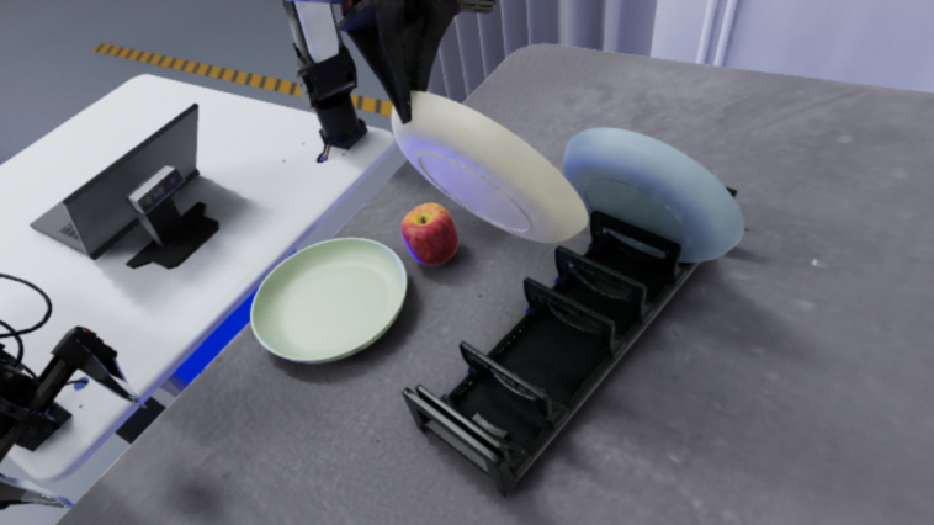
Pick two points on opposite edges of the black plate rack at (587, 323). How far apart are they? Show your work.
Real size ≈ 30.3 cm
Edge pixels: (452, 447), (635, 225)
Size in pixels = √((635 − 452)² + (447 − 225)²) = 288 px
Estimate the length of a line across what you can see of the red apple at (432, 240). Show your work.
Real size ≈ 7.5 cm
Edge pixels: (416, 207), (444, 262)
Size in pixels = √((444 − 416)² + (262 − 207)²) = 62 px
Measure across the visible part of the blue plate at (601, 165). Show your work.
Real size ≈ 18.5 cm
Edge pixels: (565, 149), (741, 237)
Size in pixels = √((741 − 565)² + (237 − 149)²) = 197 px
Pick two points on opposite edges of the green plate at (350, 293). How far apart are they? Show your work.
Real size ≈ 19.5 cm
Edge pixels: (256, 337), (402, 264)
Size in pixels = √((402 − 256)² + (337 − 264)²) = 163 px
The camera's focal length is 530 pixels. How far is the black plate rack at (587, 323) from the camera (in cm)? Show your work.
Depth = focal length × real size / size in pixels = 530 × 30.3 / 288 = 55.8 cm
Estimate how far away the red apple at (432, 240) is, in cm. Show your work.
Depth = focal length × real size / size in pixels = 530 × 7.5 / 62 = 64.1 cm
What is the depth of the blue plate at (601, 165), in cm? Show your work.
Depth = focal length × real size / size in pixels = 530 × 18.5 / 197 = 49.8 cm
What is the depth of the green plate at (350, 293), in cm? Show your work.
Depth = focal length × real size / size in pixels = 530 × 19.5 / 163 = 63.4 cm
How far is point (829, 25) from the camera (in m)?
1.267
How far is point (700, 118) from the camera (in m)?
0.767
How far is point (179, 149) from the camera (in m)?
0.780
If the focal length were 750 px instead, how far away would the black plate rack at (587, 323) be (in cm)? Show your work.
Depth = focal length × real size / size in pixels = 750 × 30.3 / 288 = 78.9 cm
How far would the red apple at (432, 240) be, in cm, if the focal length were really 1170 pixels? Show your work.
Depth = focal length × real size / size in pixels = 1170 × 7.5 / 62 = 141.5 cm
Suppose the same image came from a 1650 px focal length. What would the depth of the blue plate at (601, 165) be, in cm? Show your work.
Depth = focal length × real size / size in pixels = 1650 × 18.5 / 197 = 154.9 cm
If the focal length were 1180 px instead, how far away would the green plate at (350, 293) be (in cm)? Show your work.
Depth = focal length × real size / size in pixels = 1180 × 19.5 / 163 = 141.2 cm
